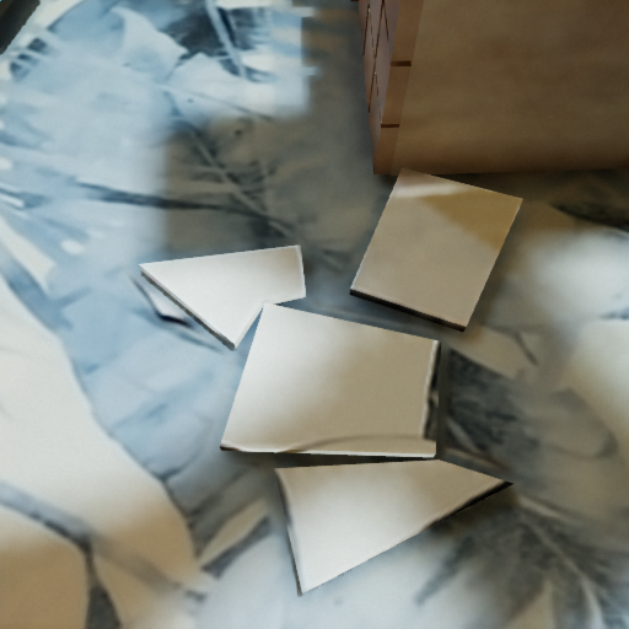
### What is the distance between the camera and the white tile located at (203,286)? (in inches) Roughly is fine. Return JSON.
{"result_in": 8}

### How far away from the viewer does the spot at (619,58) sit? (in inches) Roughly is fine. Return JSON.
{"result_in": 7}

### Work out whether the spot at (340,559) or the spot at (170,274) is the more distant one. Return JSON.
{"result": "spot at (170,274)"}

